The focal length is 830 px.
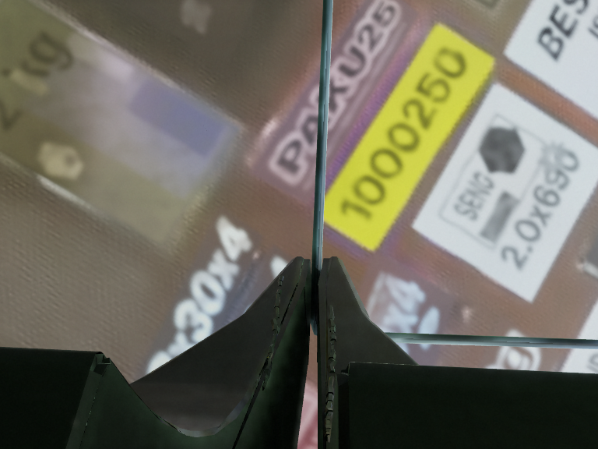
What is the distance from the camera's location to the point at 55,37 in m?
0.288

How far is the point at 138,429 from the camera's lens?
42 millimetres

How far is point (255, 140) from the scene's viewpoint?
0.297m

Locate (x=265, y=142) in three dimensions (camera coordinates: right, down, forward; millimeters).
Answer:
(-12, -29, 297)

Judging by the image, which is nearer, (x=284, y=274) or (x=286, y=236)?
(x=284, y=274)

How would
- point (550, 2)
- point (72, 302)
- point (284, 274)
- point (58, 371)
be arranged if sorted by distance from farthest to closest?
point (550, 2)
point (72, 302)
point (284, 274)
point (58, 371)

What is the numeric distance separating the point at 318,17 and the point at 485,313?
0.125m

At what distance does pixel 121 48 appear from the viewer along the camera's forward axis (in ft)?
0.956

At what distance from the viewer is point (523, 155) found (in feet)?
1.021

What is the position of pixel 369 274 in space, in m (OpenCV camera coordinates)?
(0.026, 0.018, 0.301)

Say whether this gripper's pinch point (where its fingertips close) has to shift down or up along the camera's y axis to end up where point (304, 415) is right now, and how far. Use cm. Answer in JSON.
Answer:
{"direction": "down", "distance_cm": 6.4}

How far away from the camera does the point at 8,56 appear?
28.6 centimetres

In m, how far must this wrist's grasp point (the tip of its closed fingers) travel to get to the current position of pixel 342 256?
0.156

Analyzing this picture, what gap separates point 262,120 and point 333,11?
1.90 inches

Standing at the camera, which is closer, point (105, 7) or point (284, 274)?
point (284, 274)

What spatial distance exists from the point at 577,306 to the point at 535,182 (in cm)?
5.0

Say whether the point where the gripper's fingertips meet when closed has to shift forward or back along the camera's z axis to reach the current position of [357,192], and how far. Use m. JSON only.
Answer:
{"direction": "forward", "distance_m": 0.157}

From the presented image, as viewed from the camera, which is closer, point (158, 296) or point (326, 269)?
point (326, 269)

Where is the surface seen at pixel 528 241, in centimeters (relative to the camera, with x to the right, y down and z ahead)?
(8.6, 0.6, 31.0)

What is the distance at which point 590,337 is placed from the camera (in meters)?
0.312

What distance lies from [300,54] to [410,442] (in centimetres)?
27.7

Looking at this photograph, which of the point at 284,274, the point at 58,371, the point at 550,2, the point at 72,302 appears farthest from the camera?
the point at 550,2

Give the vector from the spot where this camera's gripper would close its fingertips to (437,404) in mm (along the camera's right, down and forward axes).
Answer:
(3, 3, -112)

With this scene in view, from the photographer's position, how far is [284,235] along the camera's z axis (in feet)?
0.974

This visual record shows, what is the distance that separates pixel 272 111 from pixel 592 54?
127 millimetres

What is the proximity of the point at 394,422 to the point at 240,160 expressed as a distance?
0.873 ft

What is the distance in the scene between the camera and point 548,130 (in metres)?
0.313
